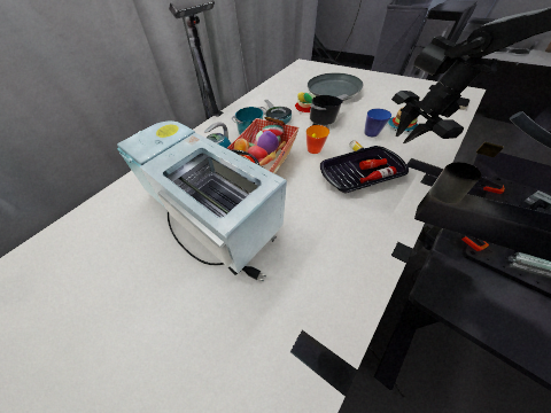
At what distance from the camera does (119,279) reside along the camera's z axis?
50.4 centimetres

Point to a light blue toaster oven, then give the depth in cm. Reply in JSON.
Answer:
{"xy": [172, 150], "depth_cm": 51.8}

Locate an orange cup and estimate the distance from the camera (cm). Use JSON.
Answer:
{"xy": [315, 142], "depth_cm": 77.6}

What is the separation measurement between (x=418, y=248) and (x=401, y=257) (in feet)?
0.546

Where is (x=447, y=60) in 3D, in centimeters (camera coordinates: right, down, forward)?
(38.1, -34.1, 58.4)

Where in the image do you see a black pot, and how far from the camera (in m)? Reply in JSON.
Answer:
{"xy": [327, 108], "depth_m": 0.864}

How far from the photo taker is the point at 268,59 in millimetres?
1736

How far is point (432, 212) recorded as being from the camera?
0.718 feet

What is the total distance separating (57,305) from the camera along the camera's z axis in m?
0.453

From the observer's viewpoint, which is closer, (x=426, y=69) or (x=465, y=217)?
(x=465, y=217)

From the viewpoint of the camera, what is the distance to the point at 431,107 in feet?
2.036

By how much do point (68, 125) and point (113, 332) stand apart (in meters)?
0.998

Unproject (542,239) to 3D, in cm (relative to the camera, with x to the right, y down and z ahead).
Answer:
(18.8, 2.4, 19.6)

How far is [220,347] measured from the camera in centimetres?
43.8

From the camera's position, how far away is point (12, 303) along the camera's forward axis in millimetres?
445

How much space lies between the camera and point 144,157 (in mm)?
488

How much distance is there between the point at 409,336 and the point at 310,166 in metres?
0.902

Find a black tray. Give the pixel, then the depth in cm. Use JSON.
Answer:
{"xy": [348, 169], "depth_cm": 77.8}

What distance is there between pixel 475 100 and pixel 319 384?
122.1cm

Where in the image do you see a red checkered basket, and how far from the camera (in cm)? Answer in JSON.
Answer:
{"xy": [251, 131], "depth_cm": 79.1}

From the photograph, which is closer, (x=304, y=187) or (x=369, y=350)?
(x=304, y=187)
